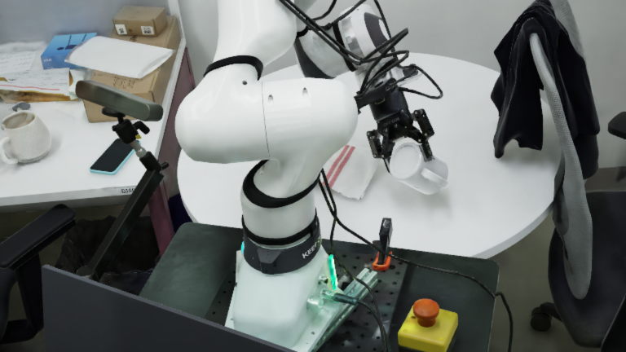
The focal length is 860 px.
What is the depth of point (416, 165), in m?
1.711
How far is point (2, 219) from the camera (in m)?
3.047
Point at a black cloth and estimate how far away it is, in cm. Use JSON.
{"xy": [524, 100], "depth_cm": 178.9}
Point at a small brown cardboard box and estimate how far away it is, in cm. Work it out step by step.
Position in the image: (138, 22)
Endpoints: (112, 19), (167, 22)
Apparent size = √((167 - 112)² + (22 - 19)²) = 55 px
True size ≈ 15.4 cm
Distance = focal length × true size / apparent size = 860 × 15.4 / 55 = 240.8 cm
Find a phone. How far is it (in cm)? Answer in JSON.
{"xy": [121, 155], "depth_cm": 208.2}
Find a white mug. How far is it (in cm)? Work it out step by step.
Position in the image: (419, 173)
Endpoints: (392, 154), (448, 184)
Apparent size = √((448 - 392)² + (184 - 154)²) = 64 px
True size ≈ 13.2 cm
Distance = focal length × true size / apparent size = 860 × 13.2 / 64 = 177.4 cm
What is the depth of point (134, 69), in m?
2.248
